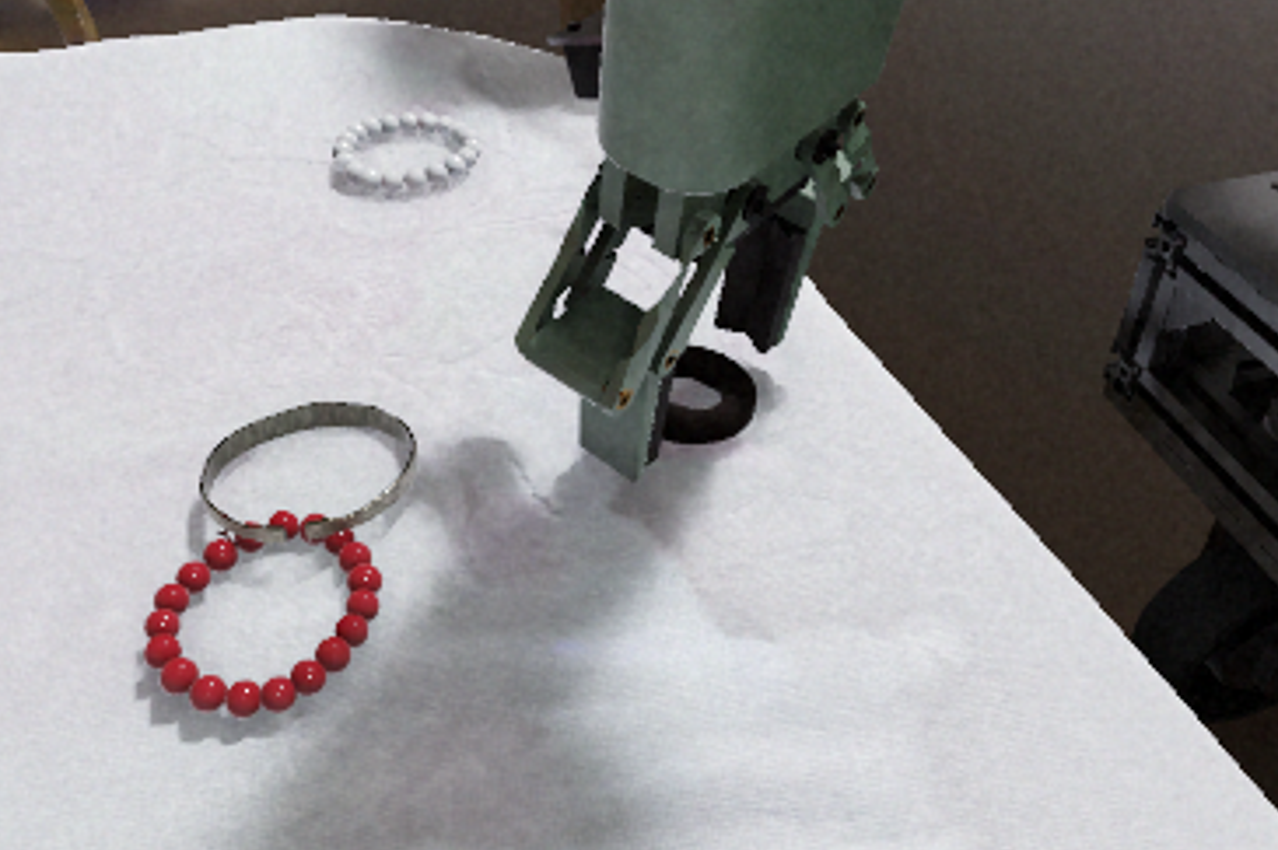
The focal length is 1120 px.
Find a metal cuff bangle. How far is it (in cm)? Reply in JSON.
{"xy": [218, 463], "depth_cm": 33.6}
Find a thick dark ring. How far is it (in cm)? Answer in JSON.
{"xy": [705, 362], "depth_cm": 37.0}
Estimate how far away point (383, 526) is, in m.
0.322
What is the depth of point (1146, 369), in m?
0.624
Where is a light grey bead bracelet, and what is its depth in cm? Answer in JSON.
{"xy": [456, 131], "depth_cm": 51.2}
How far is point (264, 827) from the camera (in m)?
0.258
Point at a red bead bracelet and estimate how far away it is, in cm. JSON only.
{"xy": [162, 617], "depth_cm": 28.7}
